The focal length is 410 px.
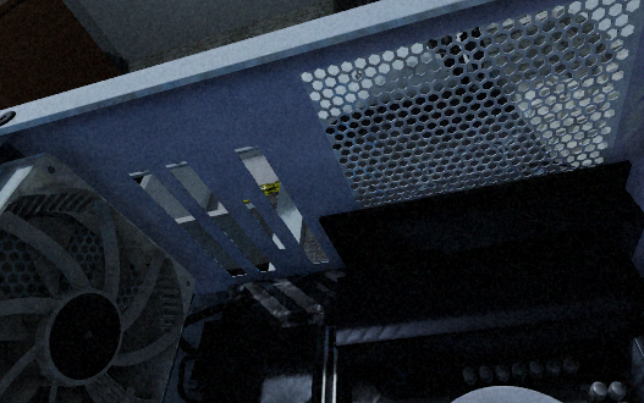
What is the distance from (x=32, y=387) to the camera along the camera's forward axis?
0.581 feet

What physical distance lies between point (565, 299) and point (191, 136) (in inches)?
7.22

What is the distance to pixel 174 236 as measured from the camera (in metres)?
0.255

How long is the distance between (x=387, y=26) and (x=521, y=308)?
13.4 cm

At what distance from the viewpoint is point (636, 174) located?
19.1cm

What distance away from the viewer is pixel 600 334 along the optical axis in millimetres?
175

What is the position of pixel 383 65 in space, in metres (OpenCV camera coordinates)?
(0.099, -0.211, 0.602)

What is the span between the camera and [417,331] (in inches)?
7.40

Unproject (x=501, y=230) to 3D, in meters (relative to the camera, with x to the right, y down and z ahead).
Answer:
(0.091, 0.013, 0.194)

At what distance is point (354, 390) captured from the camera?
0.725ft

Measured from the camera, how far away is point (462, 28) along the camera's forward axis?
5.57 inches

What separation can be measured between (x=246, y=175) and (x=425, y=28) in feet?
0.368

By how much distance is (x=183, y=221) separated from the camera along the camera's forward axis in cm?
61.8

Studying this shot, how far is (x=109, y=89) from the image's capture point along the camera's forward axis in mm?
164

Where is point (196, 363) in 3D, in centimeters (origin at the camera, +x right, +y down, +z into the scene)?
(-7.9, 10.4, 28.0)
